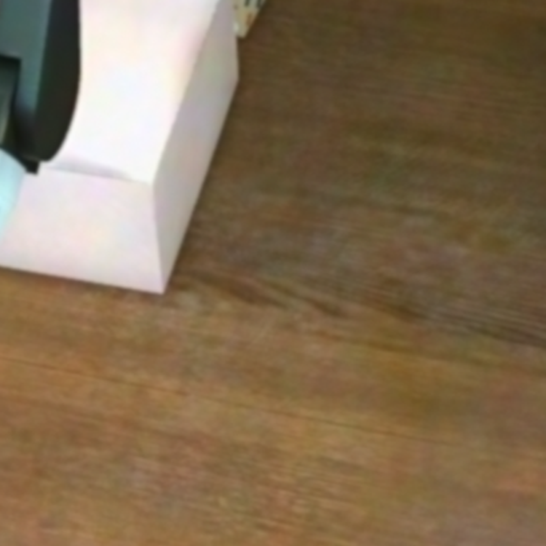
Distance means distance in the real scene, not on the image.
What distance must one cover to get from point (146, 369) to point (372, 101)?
0.820 ft

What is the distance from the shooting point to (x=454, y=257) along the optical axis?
1200 millimetres

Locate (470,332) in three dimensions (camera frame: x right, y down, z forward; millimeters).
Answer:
(115, 35, 1165)

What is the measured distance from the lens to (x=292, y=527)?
1088 mm

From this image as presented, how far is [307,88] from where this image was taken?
1289 millimetres

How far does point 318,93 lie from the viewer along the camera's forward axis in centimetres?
128.6

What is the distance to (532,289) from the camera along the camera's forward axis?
1.183m

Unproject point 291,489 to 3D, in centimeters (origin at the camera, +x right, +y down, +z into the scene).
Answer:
(1.0, 11.9, 110.3)

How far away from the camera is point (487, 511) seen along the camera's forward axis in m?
1.091

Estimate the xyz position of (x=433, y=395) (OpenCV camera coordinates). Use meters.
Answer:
(0.091, 0.069, 1.139)

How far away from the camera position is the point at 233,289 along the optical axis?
1189 millimetres

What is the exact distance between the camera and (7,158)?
3.000 feet

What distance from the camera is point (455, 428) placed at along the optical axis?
112.5 cm
